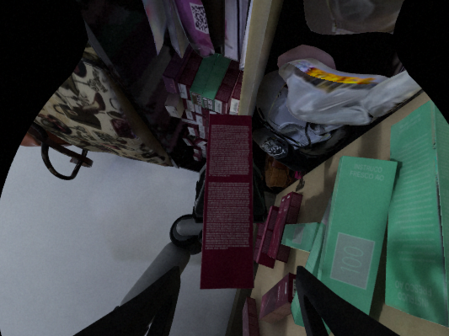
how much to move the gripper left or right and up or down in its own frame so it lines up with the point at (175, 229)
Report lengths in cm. left by 11.9 centimetres and down by 11.9 centimetres
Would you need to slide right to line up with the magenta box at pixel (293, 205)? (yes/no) yes
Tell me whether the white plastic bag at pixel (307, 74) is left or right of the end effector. right
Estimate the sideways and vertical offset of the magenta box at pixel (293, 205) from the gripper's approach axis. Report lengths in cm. right by 13.8 centimetres and down by 13.9 centimetres
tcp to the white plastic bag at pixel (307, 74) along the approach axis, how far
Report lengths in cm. 20.9 centimetres
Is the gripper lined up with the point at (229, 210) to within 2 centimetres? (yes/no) yes
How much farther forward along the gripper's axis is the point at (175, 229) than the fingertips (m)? 0.228 metres
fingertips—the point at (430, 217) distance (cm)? 14.5 centimetres
